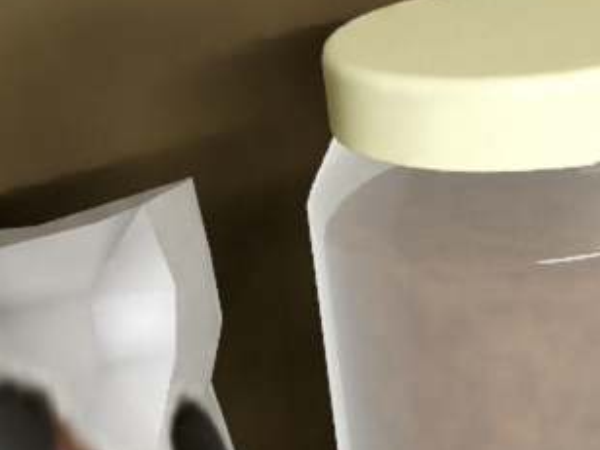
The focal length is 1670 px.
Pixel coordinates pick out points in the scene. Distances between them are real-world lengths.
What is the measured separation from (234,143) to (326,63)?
10.9 centimetres

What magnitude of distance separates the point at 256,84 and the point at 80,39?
1.68 inches

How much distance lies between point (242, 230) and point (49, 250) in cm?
15.6

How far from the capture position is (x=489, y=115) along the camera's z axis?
0.791ft

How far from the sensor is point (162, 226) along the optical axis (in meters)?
0.230

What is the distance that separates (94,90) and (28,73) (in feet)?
0.049

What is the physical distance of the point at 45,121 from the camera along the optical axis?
34.9 centimetres

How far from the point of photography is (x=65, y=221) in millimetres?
227

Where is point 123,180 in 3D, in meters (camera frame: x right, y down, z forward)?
(-0.038, -0.010, 0.361)

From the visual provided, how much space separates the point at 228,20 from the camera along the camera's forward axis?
1.198 ft

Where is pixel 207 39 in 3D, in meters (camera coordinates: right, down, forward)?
(-0.020, -0.040, 0.364)

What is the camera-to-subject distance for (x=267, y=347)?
39.0 cm

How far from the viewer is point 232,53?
0.367 metres

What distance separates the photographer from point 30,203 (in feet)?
1.154

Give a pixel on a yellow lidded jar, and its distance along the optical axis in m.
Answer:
(458, 211), 0.247 m

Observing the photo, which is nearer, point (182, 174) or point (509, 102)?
point (509, 102)
